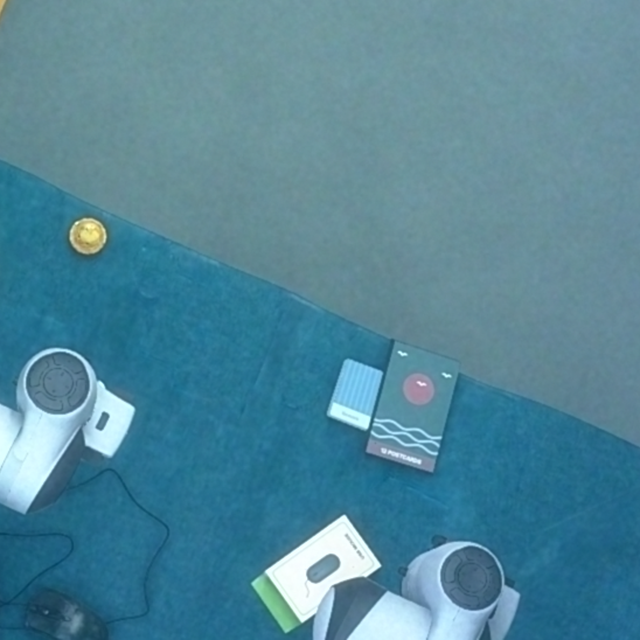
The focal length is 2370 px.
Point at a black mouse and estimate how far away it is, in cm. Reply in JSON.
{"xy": [75, 617], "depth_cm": 306.5}
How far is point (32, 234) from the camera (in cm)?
320.8
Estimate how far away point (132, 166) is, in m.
4.005
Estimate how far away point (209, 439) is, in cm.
316.8
